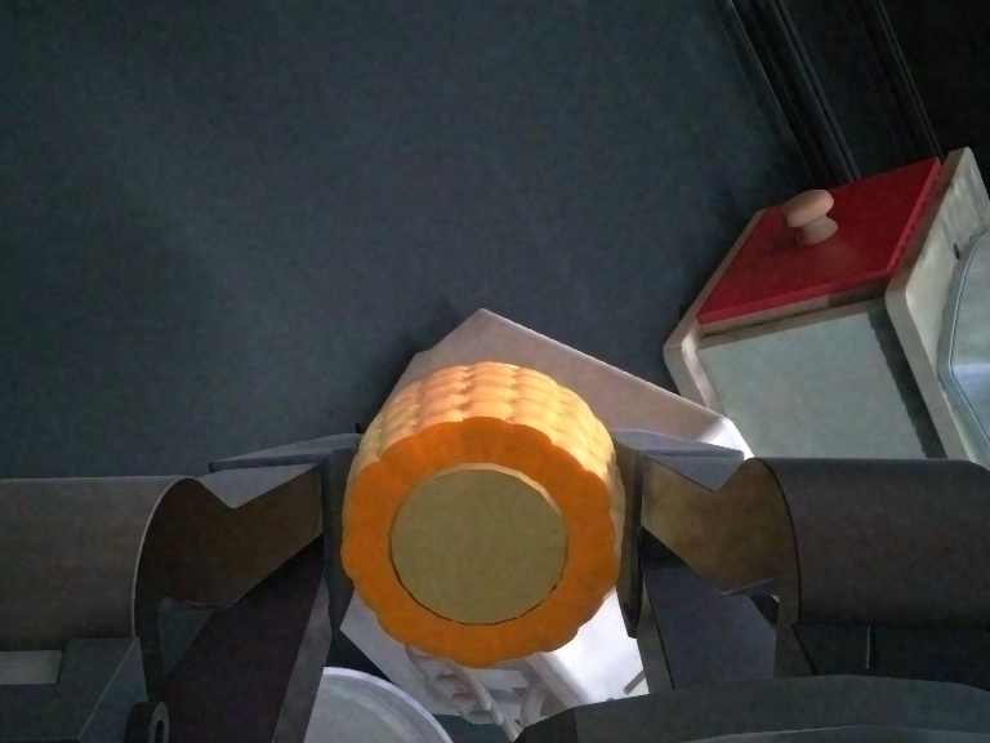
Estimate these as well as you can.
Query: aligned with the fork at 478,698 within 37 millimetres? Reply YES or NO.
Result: NO
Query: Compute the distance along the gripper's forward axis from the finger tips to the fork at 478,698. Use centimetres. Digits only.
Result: 5.2
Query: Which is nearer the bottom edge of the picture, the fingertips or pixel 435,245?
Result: the fingertips
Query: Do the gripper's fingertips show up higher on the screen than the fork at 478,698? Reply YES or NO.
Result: YES
